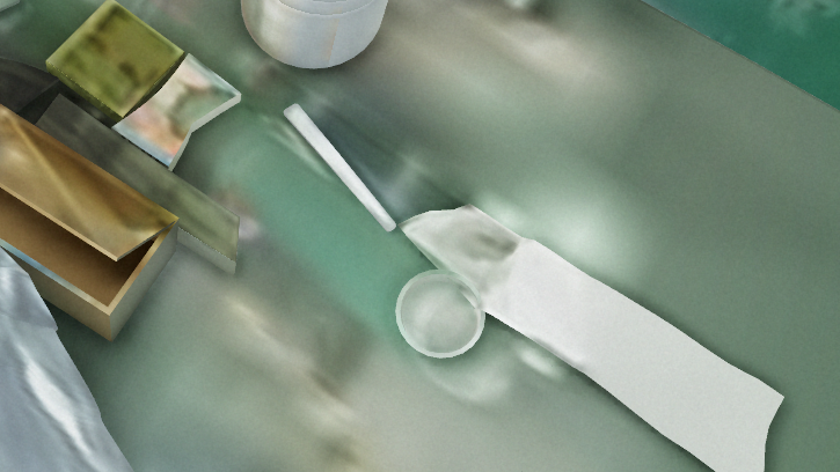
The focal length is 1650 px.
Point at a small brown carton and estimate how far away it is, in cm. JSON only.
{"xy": [14, 186], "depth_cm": 80.0}
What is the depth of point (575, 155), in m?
0.922
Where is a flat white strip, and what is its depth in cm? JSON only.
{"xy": [656, 376], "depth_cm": 87.3}
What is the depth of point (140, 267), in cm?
81.0
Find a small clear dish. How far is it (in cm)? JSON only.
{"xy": [440, 304], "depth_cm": 88.0}
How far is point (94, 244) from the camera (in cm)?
79.4
